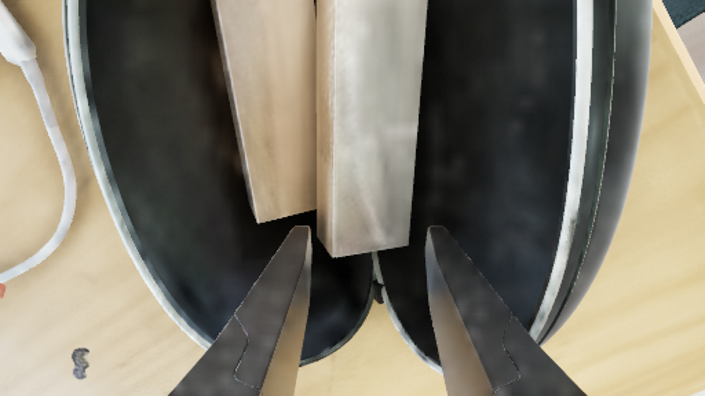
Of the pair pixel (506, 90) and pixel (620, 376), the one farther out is pixel (620, 376).
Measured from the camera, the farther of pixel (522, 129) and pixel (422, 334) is pixel (422, 334).
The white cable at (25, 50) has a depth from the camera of 15 centimeters.
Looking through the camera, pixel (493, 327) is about 10 centimeters away.
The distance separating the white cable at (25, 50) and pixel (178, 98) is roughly 5 centimeters.
